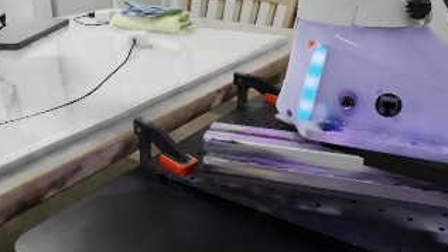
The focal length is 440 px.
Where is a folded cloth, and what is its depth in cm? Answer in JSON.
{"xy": [164, 21], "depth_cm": 106.3}
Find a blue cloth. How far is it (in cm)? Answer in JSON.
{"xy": [130, 12], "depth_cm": 113.9}
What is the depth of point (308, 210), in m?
0.41
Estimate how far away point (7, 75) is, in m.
0.74
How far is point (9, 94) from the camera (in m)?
0.65
